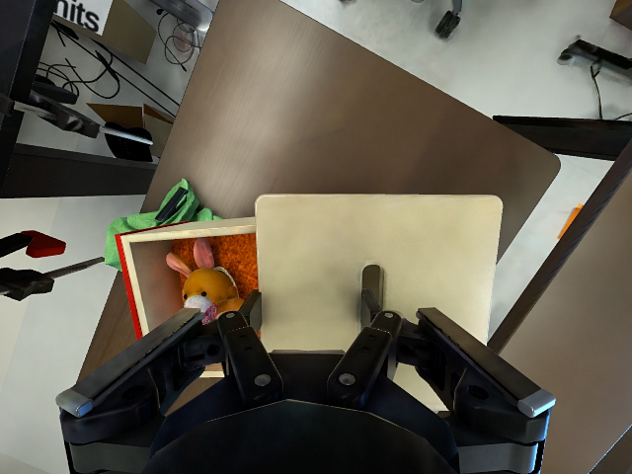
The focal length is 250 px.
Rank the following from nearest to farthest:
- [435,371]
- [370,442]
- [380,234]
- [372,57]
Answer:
[370,442]
[435,371]
[380,234]
[372,57]

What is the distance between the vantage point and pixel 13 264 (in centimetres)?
111.0

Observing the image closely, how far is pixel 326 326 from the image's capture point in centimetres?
16.7

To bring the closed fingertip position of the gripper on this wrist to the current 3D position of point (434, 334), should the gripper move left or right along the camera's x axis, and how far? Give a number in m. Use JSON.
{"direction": "right", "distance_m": 0.055}

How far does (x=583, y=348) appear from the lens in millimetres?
215

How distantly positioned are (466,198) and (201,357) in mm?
168

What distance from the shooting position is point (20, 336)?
117.7 cm

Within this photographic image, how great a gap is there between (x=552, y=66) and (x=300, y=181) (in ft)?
3.825

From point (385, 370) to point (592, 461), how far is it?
30.6cm

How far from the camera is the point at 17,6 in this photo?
0.853 feet

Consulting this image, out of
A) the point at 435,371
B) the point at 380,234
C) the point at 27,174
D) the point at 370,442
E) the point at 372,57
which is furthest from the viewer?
the point at 27,174

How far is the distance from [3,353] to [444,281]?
76.19 inches

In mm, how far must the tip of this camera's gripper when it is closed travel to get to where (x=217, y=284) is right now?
73

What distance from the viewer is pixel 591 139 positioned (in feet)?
0.925

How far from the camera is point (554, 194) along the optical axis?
3.233ft

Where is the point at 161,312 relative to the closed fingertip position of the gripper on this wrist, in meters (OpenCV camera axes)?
(-0.121, 0.017, 0.025)

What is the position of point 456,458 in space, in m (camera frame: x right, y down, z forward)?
(0.036, 0.057, 0.065)

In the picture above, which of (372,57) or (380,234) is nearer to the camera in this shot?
(380,234)

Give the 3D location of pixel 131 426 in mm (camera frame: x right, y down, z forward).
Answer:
(-54, 55, 74)

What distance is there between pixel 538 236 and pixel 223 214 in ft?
4.008

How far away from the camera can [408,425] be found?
0.070 meters

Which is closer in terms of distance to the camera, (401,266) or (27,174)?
(401,266)

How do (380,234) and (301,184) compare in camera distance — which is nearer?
(380,234)

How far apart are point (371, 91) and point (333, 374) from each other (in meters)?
0.315

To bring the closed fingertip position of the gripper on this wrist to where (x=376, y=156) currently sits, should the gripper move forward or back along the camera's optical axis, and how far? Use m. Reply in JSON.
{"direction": "forward", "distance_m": 0.134}

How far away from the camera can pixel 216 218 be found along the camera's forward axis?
322 mm

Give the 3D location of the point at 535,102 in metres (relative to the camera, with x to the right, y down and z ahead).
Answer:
(0.799, -0.490, 0.926)
